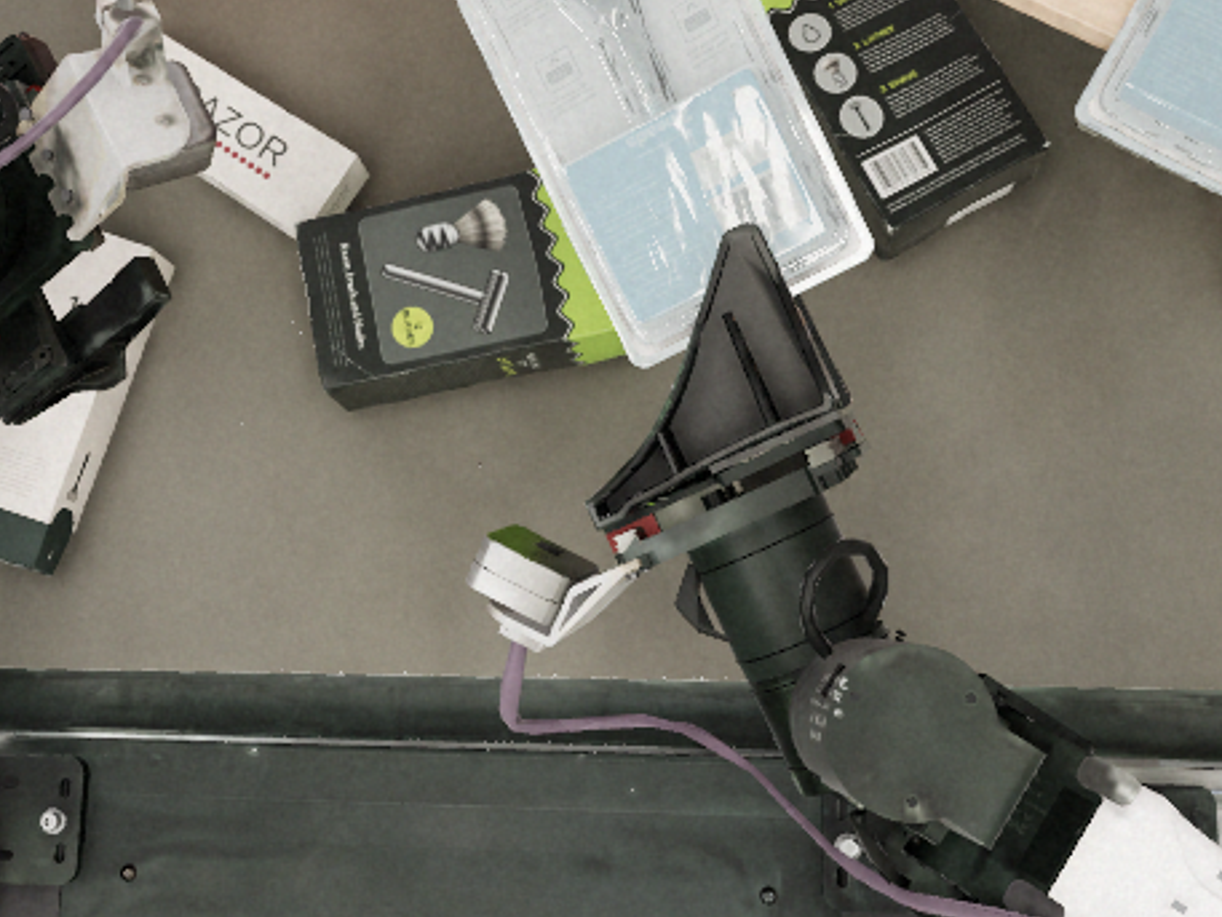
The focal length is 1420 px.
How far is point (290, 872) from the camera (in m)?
0.781
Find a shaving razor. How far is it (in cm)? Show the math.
Position in the image: (704, 143)
Edges: (524, 140), (770, 23)
Apparent span = sqrt((770 - 524)^2 + (140 - 23)^2) = 272 px
Physical span: about 10.6 cm
Depth = focal length * physical span / apparent span = 1420 * 10.6 / 272 = 55.3 cm
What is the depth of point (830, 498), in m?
0.786
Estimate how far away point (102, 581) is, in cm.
82.3
